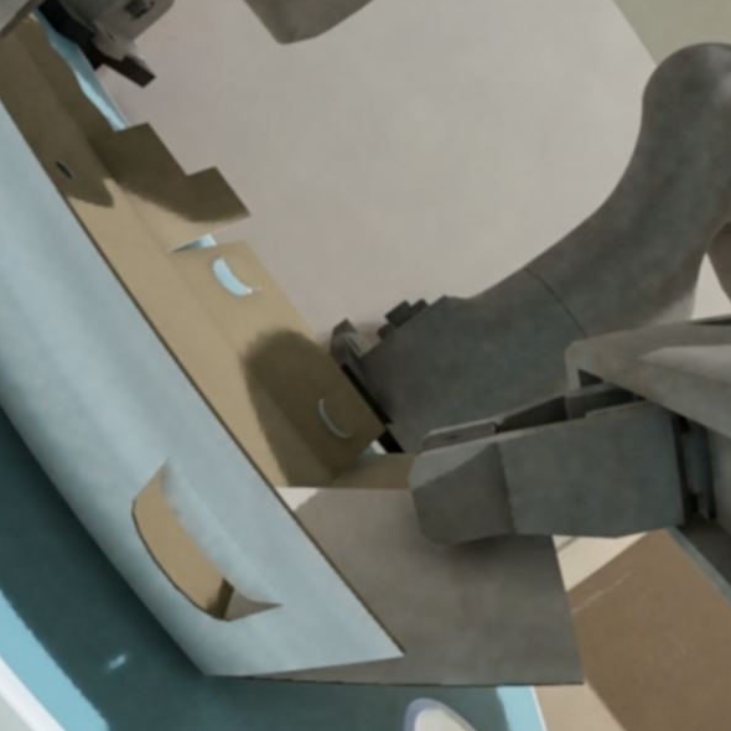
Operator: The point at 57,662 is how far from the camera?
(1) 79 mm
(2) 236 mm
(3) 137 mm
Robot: (1)
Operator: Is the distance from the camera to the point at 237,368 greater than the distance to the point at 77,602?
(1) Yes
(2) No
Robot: (1)
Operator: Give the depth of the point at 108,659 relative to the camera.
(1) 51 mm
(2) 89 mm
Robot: (2)
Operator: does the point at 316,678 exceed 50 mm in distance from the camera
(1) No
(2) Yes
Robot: (2)
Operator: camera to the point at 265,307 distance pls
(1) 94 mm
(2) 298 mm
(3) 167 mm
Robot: (2)
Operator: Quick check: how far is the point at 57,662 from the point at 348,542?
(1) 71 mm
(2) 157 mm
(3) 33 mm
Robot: (1)
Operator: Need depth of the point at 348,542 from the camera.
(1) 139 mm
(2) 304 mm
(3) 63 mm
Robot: (1)
